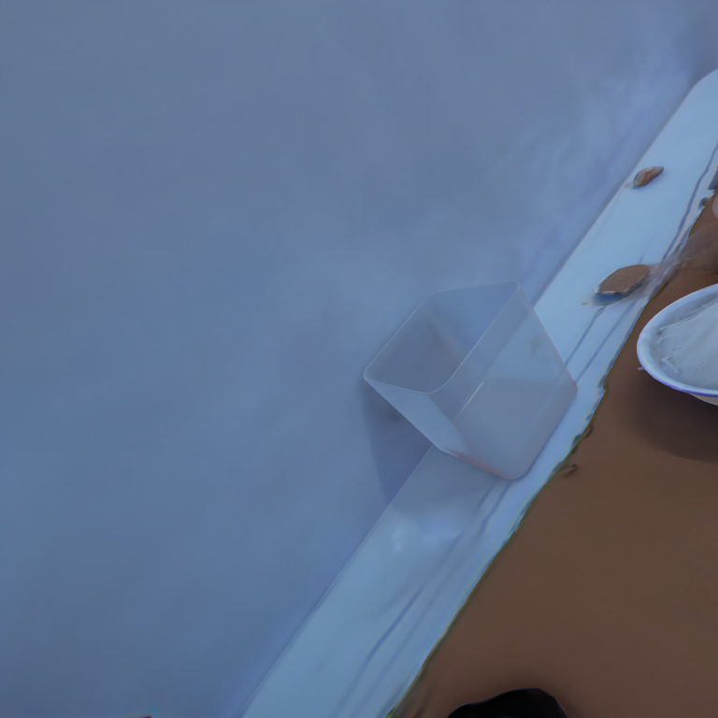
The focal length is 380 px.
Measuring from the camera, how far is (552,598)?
260 millimetres

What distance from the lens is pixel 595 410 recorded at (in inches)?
13.32

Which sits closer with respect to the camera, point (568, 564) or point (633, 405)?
point (568, 564)

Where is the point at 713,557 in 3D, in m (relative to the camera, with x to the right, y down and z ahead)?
(0.206, 0.115, 0.222)

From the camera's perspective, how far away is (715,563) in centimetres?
22.0

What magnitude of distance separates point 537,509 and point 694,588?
0.10 metres

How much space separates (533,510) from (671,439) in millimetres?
113

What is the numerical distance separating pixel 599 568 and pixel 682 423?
127 millimetres

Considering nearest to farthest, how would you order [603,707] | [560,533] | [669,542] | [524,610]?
[603,707], [669,542], [524,610], [560,533]

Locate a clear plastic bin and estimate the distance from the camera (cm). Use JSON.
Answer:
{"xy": [454, 367], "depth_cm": 45.3}

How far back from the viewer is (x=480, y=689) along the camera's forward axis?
250 millimetres

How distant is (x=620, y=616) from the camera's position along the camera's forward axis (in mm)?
231

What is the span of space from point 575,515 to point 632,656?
0.292ft

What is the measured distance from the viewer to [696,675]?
0.640 ft

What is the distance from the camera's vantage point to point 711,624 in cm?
20.4

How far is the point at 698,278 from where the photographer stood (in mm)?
369

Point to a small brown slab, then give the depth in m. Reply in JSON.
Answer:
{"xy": [624, 275], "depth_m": 0.435}

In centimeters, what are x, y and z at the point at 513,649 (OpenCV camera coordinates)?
(10.3, 19.2, 25.4)

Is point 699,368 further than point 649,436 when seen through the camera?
No
